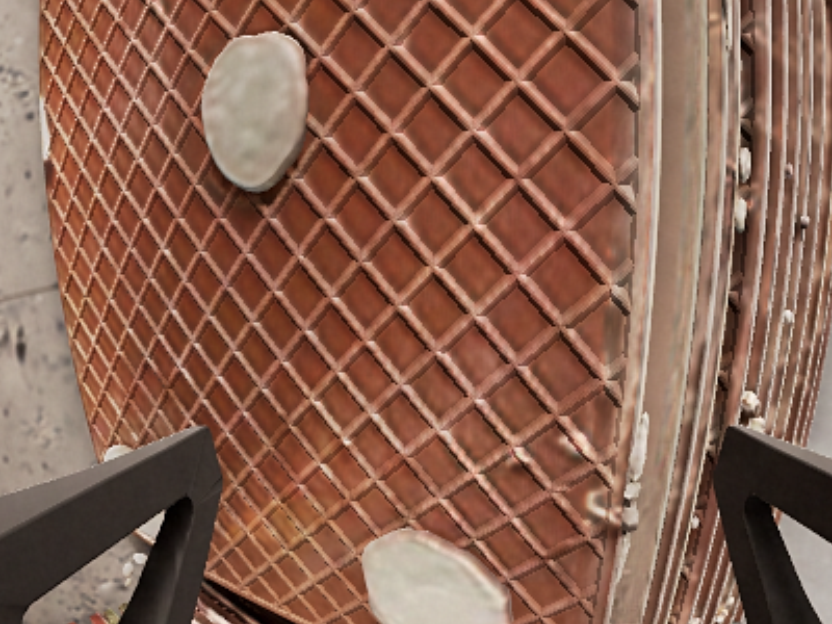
Gripper pointing at the surface at (x=294, y=404) with under 2.7 cm of offset from its axis?
No
My fingers need to get to the surface at (x=729, y=82). Left or right, up or down, forward or back, by how much each? Use cm. Number only. Use signs: + is right and up and forward.
5.9, 6.8, 4.5
how far ahead of the gripper tips is the surface at (x=294, y=404) along its axis
Use cm. Number only.
6.5
